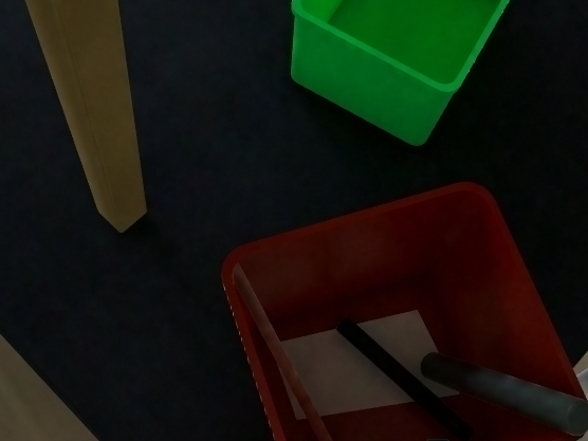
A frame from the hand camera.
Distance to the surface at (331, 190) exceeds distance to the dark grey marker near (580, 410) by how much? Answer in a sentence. The surface at (331, 190) sits deeper in the scene than the dark grey marker near (580, 410), by 148 mm.
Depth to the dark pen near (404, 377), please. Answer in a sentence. The dark pen near (404, 377) has a depth from the camera of 438 mm.
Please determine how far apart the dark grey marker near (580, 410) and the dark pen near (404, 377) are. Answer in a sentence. The distance of the dark grey marker near (580, 410) from the dark pen near (404, 377) is about 111 mm.
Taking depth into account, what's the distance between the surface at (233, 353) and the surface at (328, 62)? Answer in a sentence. The direct distance between the surface at (233, 353) and the surface at (328, 62) works out to 174 mm.
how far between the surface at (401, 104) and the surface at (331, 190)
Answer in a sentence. The straight-line distance between the surface at (401, 104) and the surface at (331, 190) is 66 mm.
